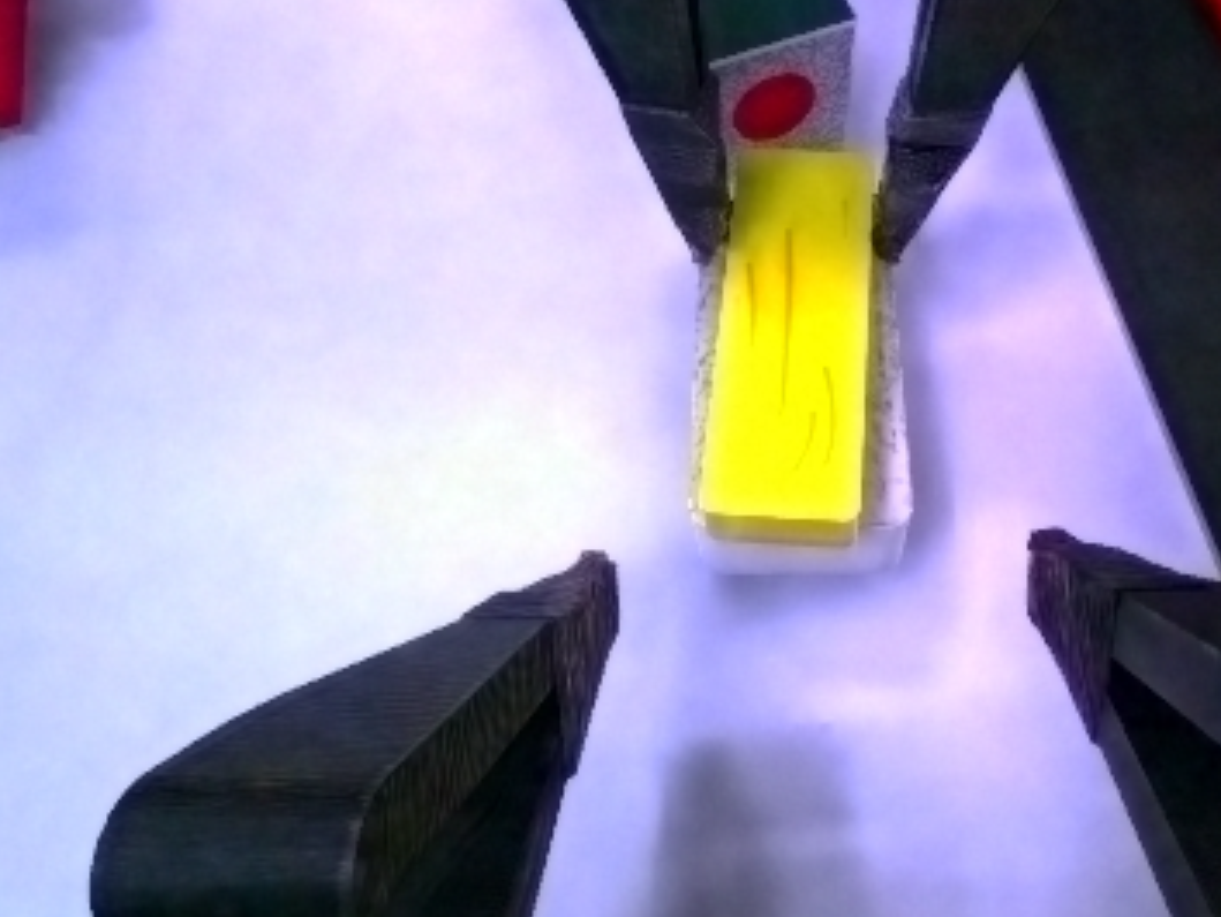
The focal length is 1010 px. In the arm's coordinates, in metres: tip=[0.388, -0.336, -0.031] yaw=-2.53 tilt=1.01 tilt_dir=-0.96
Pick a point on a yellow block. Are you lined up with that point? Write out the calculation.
Yellow block: at (773, 254)
Where the gripper would land, going straight down: (817, 638)
Offset right in the picture ≈ -0.006 m
Offset up in the picture ≈ 0.058 m
Picture right, in the arm's axes = (cos(yaw), sin(yaw)) = (cos(-2.53), sin(-2.53)) = (-0.819, -0.574)
Picture up, in the arm's axes = (-sin(yaw), cos(yaw)) = (0.574, -0.819)
Move = offset right * picture right + offset up * picture up = -0.006 * (-0.819, -0.574) + 0.058 * (0.574, -0.819) = (0.038, -0.044) m
Goal = tip + move = (0.388, -0.336) + (0.038, -0.044) = (0.426, -0.380) m
Distance to move = sqrt(0.038^2 + (-0.044)^2) = 0.058 m
Lined up (within 0.02 m)? 0.058 >= 0.02, so no
